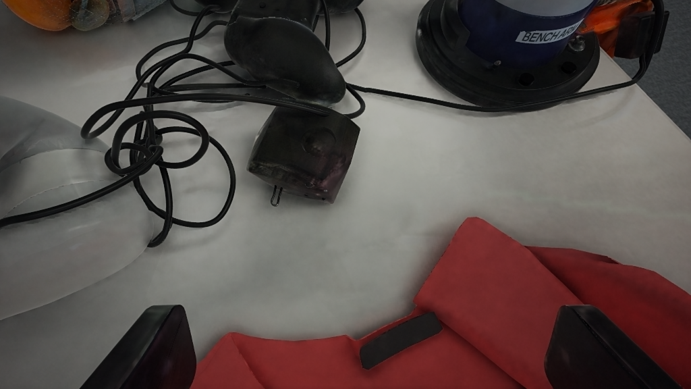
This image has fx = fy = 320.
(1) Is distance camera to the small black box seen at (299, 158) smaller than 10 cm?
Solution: No
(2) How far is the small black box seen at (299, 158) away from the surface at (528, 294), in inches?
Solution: Approx. 6.3 in
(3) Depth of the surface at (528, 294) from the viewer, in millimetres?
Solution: Approx. 193 mm
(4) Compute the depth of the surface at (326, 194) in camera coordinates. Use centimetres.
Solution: Approx. 21.9 cm
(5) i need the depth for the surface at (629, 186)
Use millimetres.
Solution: Approx. 242 mm
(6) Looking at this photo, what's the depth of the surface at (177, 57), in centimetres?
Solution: Approx. 26.9 cm
